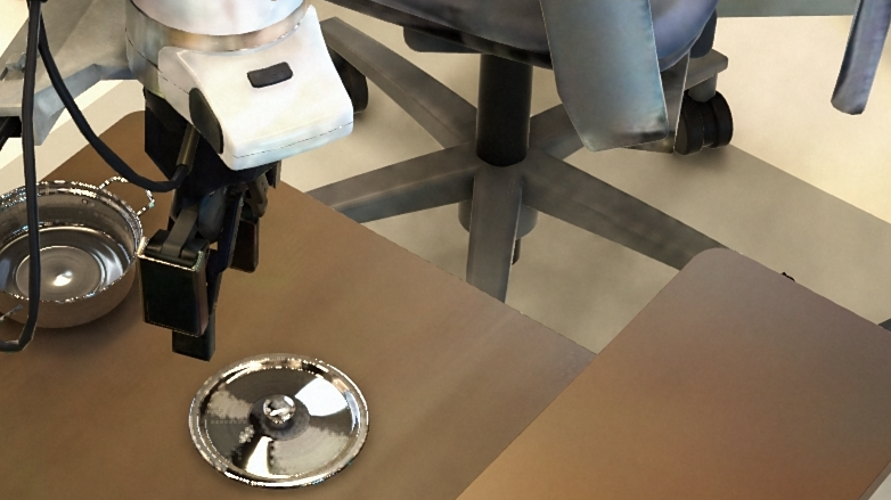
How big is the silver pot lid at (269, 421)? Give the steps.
Actual span ≈ 9.8 cm
Opposite edges: (189, 421), (369, 421)
Span in pixels = 369 - 189 = 180 px
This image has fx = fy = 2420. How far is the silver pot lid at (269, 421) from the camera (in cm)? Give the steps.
Distance = focal length × actual span / span in pixels = 2420 × 9.8 / 180 = 131.8 cm
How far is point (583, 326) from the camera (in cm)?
238.3
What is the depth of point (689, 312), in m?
1.22
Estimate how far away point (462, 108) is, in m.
2.35
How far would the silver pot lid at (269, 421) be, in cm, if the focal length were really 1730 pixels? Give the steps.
Distance = focal length × actual span / span in pixels = 1730 × 9.8 / 180 = 94.2 cm
